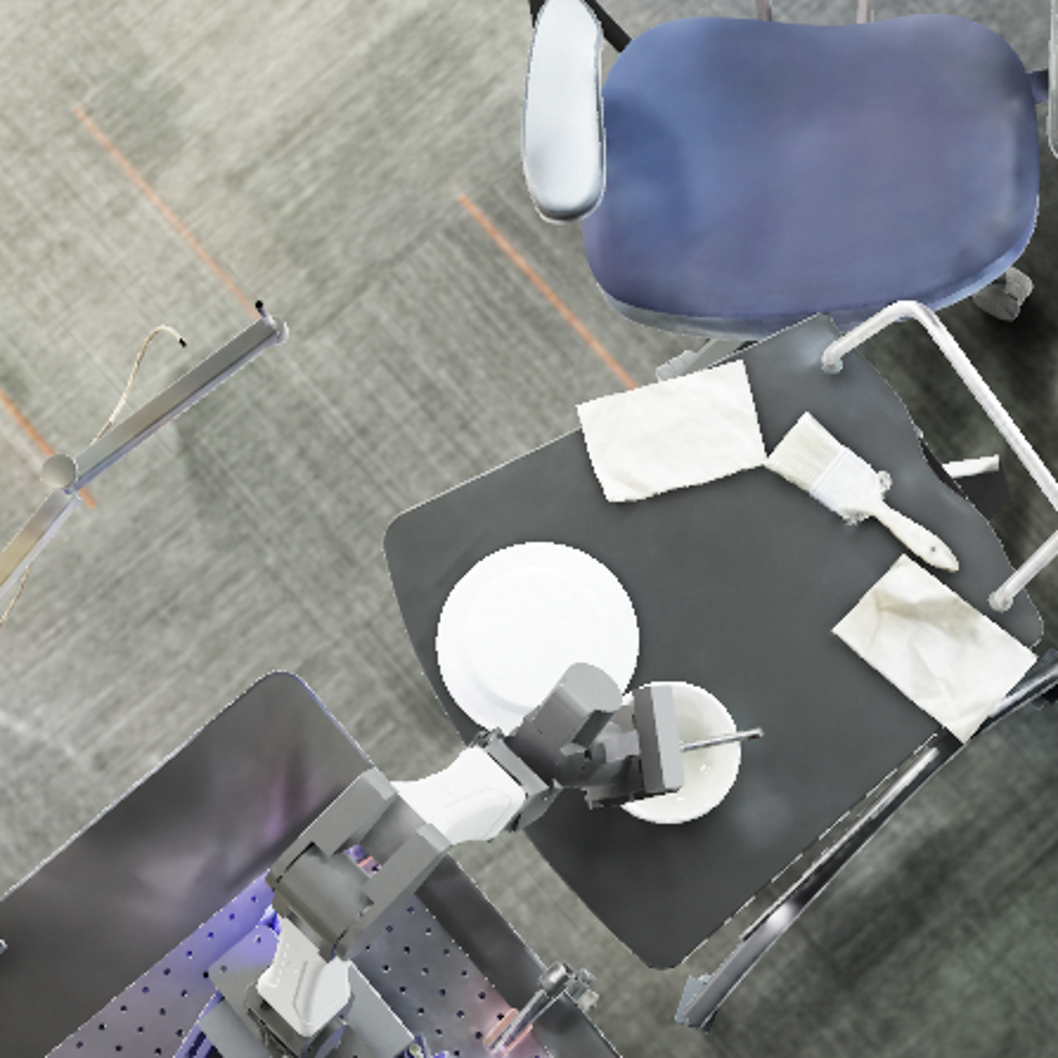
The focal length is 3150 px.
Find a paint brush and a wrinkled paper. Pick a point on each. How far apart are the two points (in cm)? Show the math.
Paint brush: pixel (860, 488), depth ≈ 302.4 cm
Wrinkled paper: pixel (635, 457), depth ≈ 305.3 cm
Gap across the image ≈ 21.7 cm
Depth gap = 305.3 − 302.4 = 2.9 cm
Total distance = √(gap across the image² + depth gap²) = √(21.7² + 2.9²) = 21.9 cm
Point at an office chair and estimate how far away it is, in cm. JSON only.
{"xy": [715, 200], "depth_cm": 332.6}
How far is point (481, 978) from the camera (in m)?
2.857
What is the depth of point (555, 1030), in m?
2.850
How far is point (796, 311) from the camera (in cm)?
330.4
